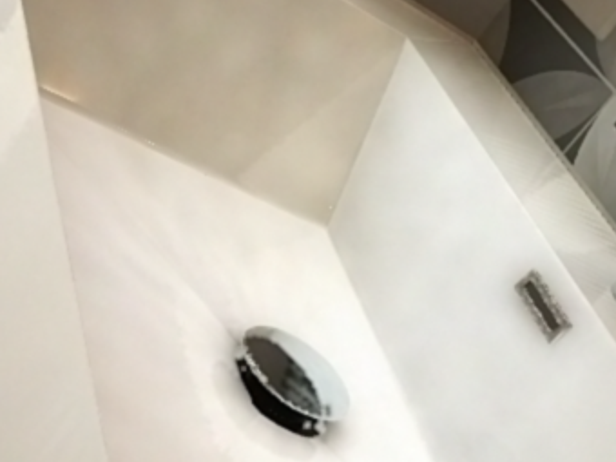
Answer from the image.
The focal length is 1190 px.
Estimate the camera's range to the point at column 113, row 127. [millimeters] 733
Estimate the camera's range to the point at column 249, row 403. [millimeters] 603
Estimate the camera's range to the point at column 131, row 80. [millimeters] 739
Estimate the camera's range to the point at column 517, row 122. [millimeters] 864
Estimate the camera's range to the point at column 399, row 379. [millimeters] 709
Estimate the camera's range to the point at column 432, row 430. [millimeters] 672
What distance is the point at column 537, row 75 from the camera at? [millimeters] 916
